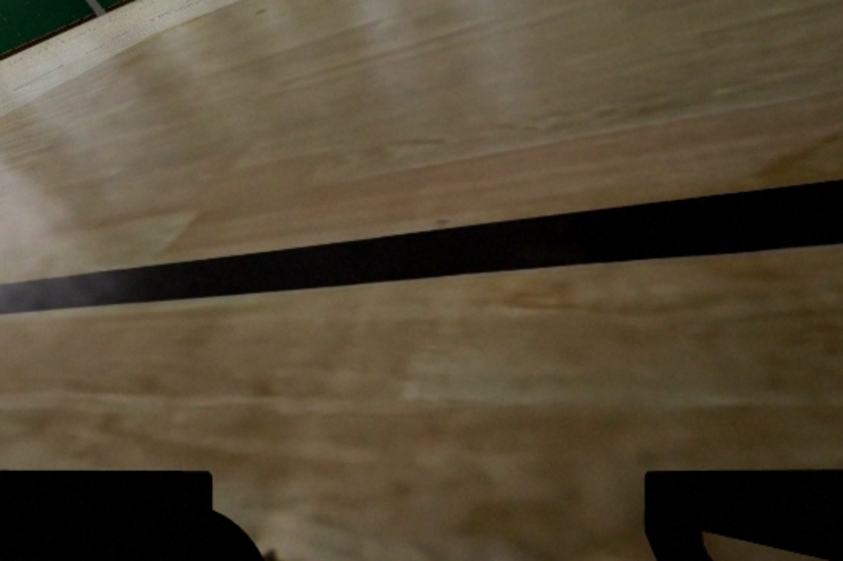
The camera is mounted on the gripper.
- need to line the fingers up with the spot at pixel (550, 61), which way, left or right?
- right
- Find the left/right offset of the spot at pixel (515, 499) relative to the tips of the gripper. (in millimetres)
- right: 23 mm
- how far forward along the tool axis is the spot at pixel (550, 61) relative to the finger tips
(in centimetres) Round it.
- 27 cm
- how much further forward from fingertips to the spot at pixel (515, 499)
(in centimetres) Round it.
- 3 cm
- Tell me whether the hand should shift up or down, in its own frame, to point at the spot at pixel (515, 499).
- down
